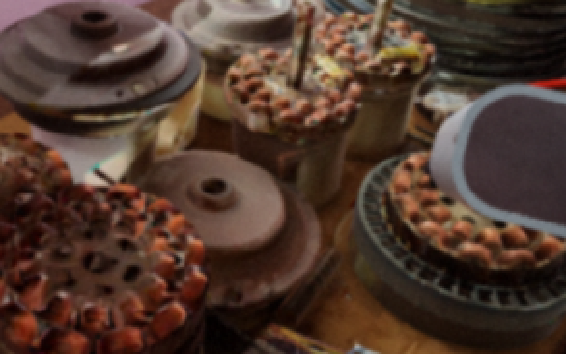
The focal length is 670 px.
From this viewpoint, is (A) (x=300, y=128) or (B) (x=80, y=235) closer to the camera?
(B) (x=80, y=235)

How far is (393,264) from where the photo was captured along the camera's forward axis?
0.515 m

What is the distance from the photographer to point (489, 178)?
24.7 cm

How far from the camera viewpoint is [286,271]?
0.504 m

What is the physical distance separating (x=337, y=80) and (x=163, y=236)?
0.281 metres

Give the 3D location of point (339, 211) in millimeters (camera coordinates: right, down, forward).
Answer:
(50, 32, 624)

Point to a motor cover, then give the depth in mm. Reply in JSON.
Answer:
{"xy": [105, 72], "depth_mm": 470}

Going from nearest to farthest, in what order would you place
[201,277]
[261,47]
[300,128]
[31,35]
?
[201,277] → [31,35] → [300,128] → [261,47]

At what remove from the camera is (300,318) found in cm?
50.6

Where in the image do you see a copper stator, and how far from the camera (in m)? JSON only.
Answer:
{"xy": [273, 107], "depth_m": 0.561}

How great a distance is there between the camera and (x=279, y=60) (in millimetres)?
623

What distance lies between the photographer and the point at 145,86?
18.89 inches

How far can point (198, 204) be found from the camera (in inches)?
19.89

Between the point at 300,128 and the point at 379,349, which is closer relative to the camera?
the point at 379,349

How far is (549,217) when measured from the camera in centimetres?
24.6

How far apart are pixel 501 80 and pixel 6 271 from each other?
2.101ft

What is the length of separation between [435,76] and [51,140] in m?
0.467

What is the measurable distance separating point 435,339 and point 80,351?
1.015 ft

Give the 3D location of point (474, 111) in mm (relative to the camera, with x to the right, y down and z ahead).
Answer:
(67, -23, 248)
